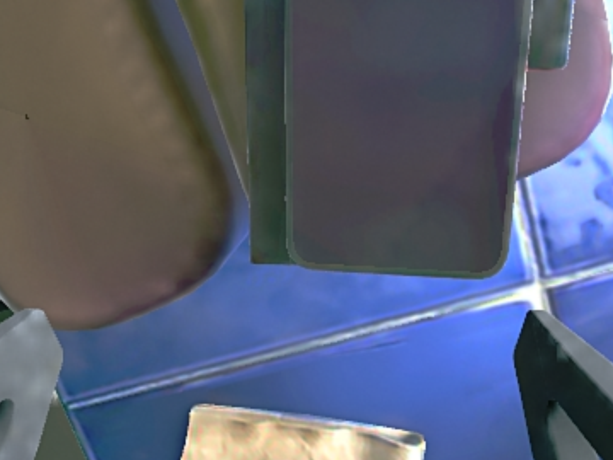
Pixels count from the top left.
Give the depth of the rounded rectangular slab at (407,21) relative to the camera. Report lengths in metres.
0.140 m

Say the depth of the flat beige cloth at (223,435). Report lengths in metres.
0.311 m

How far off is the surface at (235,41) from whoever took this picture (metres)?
0.163 m

